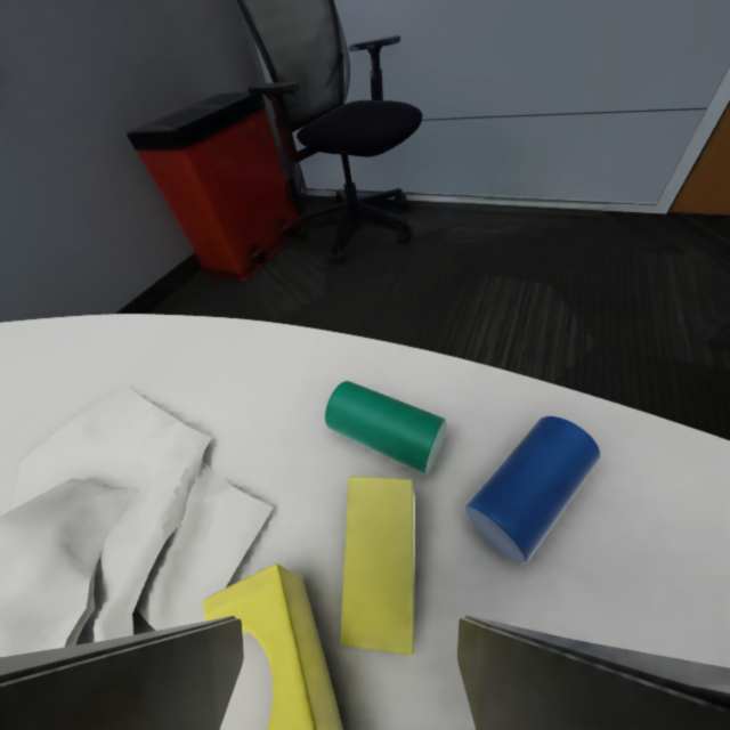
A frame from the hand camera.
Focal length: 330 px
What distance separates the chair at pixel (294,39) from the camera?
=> Roughly 133.2cm from the viewpoint.
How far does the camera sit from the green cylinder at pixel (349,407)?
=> Its depth is about 17.3cm.
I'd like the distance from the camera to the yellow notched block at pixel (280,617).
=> 11.5cm.
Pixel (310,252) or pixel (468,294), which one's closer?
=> Pixel (468,294), by the look of it.
